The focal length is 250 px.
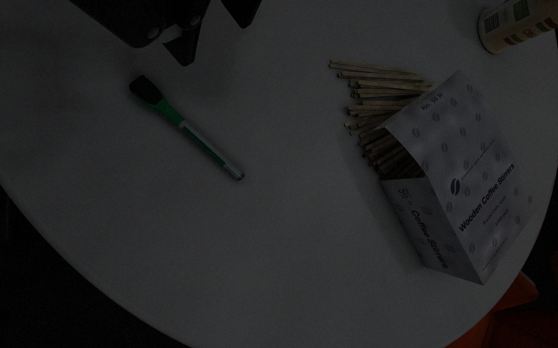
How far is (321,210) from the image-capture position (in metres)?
0.277

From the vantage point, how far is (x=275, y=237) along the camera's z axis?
25.5cm

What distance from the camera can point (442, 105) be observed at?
27.5cm

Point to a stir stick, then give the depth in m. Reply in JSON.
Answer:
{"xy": [403, 102], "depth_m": 0.321}

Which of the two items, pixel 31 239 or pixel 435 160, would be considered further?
pixel 31 239

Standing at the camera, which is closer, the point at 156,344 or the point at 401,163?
the point at 401,163

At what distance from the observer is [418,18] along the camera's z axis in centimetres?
35.6

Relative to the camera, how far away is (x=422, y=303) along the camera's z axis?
325mm

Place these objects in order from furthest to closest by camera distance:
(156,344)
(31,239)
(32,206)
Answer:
(156,344) → (31,239) → (32,206)

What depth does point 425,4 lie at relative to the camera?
1.195 feet

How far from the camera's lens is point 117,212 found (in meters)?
0.205

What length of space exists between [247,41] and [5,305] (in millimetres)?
1033

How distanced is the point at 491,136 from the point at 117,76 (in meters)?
0.401

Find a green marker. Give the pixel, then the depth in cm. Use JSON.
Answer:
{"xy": [192, 133], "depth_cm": 22.1}

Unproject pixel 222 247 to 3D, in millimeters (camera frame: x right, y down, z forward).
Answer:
(-54, 70, 235)

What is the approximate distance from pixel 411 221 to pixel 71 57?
0.378 metres

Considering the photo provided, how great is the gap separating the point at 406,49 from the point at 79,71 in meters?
0.381

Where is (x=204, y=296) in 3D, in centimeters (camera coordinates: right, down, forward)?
(-6.9, 11.3, 22.6)

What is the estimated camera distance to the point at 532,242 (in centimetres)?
43.0
